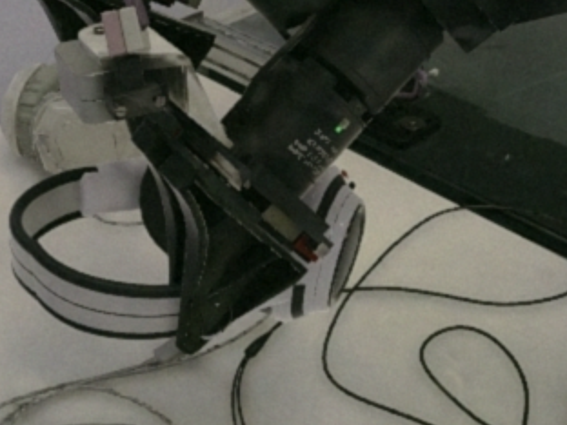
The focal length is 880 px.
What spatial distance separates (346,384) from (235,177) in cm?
32.3

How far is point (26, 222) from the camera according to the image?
0.520 meters

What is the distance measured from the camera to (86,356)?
68.6 centimetres

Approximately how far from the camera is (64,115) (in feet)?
2.722

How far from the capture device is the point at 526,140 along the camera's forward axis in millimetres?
934

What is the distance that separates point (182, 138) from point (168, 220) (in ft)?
0.197

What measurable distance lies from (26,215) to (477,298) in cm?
39.3

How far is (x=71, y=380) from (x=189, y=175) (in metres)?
0.333

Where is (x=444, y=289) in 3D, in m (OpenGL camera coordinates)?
(0.134, -0.065, -0.753)

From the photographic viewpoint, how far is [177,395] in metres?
0.656

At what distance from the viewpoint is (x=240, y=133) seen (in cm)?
42.1

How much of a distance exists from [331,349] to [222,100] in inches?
16.08

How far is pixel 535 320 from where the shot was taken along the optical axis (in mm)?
724

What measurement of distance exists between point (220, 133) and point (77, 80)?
0.068 meters

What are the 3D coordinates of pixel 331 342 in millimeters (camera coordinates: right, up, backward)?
(37, -103, -702)

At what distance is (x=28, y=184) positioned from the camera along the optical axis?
34.56 inches

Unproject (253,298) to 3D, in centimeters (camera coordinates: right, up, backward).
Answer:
(-1.6, -4.6, -46.5)

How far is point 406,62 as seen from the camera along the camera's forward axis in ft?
1.399
